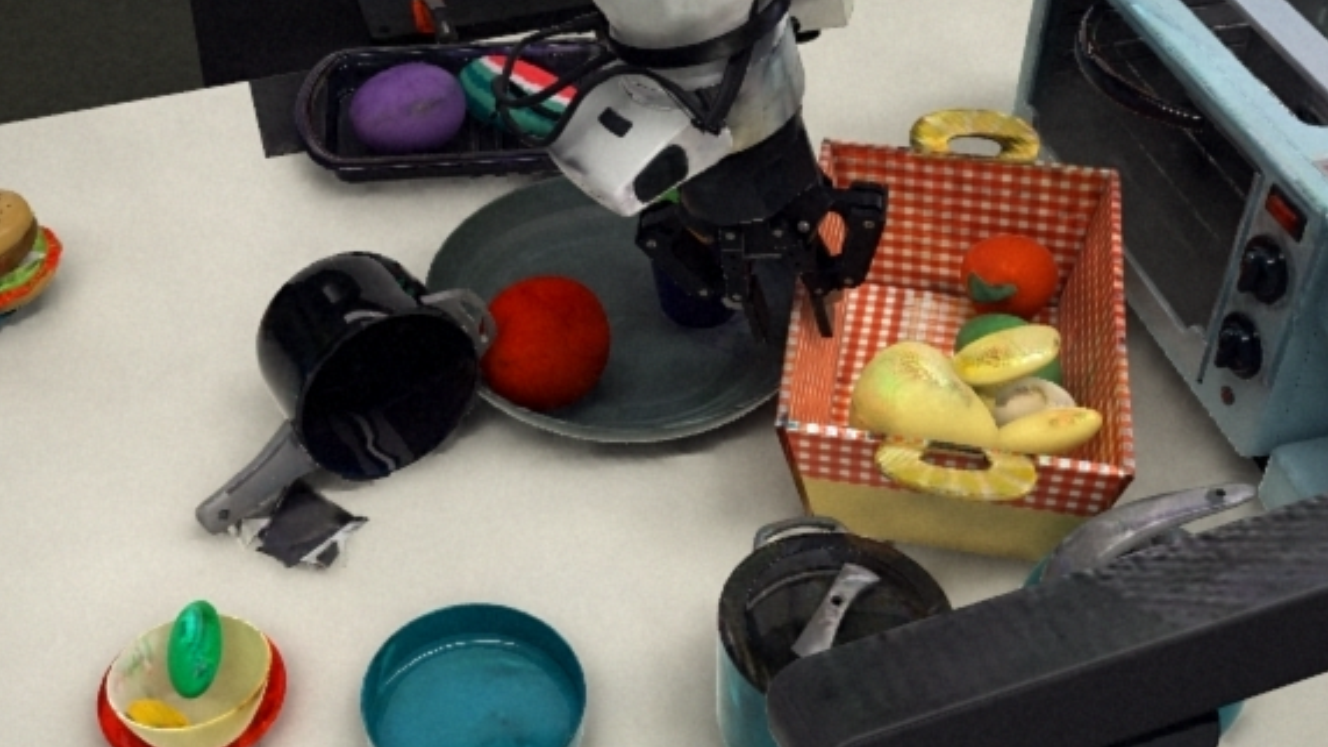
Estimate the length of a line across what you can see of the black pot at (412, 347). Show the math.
Real size ≈ 11.1 cm
Edge pixels: (265, 383), (441, 444)
Size in the image = √((441 − 265)² + (444 − 383)²) = 186 px
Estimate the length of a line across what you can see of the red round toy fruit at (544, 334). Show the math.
Real size ≈ 7.9 cm
Edge pixels: (544, 276), (544, 409)
Size in the image = 409 − 276 = 133 px
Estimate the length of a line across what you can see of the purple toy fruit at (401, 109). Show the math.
Real size ≈ 8.2 cm
Edge pixels: (348, 109), (464, 109)
Size in the image = 464 − 348 = 116 px
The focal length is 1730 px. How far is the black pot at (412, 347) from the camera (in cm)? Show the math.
Depth = focal length × real size / size in the image = 1730 × 11.1 / 186 = 103.2 cm
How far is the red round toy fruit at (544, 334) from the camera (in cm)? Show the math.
Depth = focal length × real size / size in the image = 1730 × 7.9 / 133 = 102.8 cm
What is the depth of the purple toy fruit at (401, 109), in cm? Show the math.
Depth = focal length × real size / size in the image = 1730 × 8.2 / 116 = 122.3 cm
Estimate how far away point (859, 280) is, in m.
0.94
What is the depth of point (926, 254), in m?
1.11
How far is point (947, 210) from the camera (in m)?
1.09
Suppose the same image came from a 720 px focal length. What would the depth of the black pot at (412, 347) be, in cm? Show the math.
Depth = focal length × real size / size in the image = 720 × 11.1 / 186 = 43.0 cm
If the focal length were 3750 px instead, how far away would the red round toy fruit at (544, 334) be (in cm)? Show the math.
Depth = focal length × real size / size in the image = 3750 × 7.9 / 133 = 222.7 cm
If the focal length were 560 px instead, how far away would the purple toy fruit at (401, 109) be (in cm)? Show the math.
Depth = focal length × real size / size in the image = 560 × 8.2 / 116 = 39.6 cm
